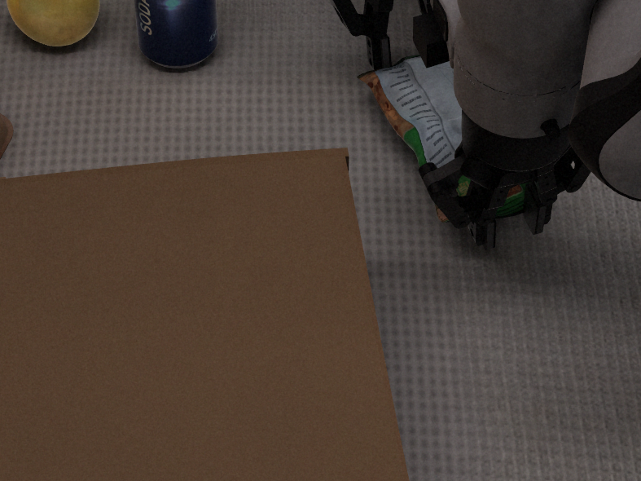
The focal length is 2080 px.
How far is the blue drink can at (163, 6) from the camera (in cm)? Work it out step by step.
Actual size ≈ 6.5 cm
Opposite edges: (134, 8), (216, 3)
Apparent size = √((216 - 134)² + (8 - 3)²) = 82 px
Depth = focal length · actual size / apparent size = 2080 · 6.5 / 82 = 164.9 cm
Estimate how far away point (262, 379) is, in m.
1.270
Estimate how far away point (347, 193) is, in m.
1.389
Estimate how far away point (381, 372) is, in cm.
127.4
